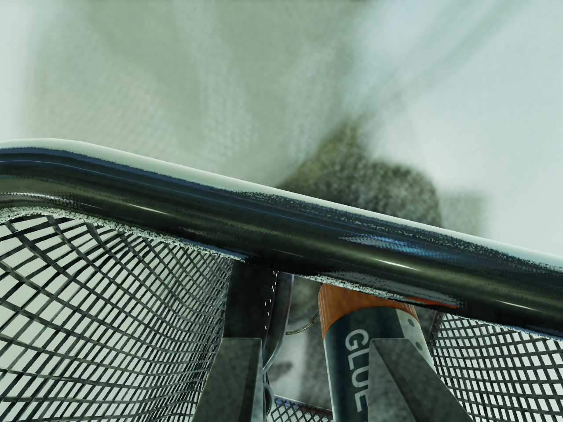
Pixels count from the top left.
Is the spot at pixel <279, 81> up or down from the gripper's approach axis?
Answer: Up
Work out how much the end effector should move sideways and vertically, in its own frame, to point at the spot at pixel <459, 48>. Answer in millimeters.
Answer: 47 millimeters to the right, 77 millimeters up
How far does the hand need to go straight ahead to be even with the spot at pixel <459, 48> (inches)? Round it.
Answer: About 2 inches
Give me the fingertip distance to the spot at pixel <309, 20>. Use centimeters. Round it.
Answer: About 11 centimeters
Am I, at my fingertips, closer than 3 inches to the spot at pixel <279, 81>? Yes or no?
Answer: No
